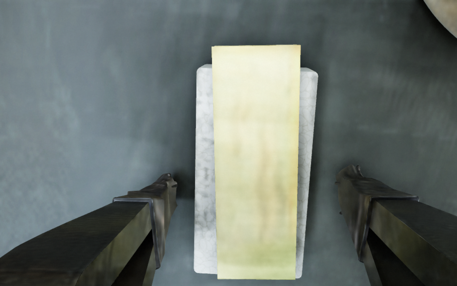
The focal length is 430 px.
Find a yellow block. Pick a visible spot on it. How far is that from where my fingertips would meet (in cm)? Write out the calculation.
Where the fingertips would meet: at (255, 182), depth: about 15.1 cm
Yellow block: at (243, 171), depth: about 12.8 cm
Ahead = object depth - fingertip depth = 12.8 - 15.1 = -2.3 cm
Right of the fingertips: about -0.5 cm
Down from the fingertips: about -0.5 cm
Straight-line distance = sqrt(ahead^2 + right^2 + down^2) = sqrt((-2.3)^2 + (-0.5)^2 + (-0.5)^2) = 2.4 cm
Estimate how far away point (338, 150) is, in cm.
15.5
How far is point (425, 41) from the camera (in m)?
0.145
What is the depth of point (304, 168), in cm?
13.8
